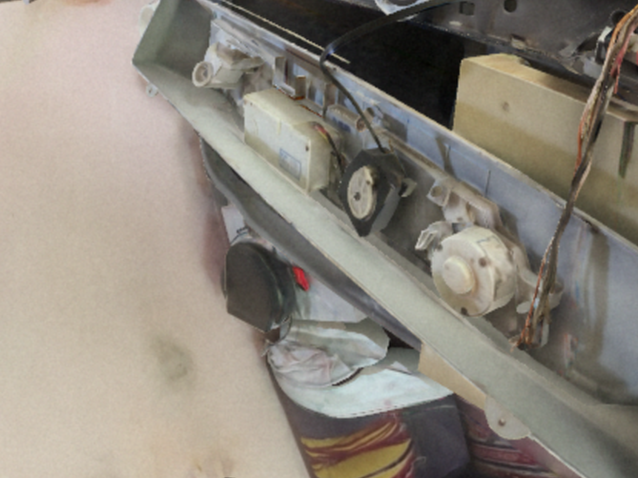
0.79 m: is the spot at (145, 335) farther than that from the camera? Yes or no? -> yes
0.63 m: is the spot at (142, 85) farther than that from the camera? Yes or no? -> yes
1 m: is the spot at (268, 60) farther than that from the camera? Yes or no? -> no
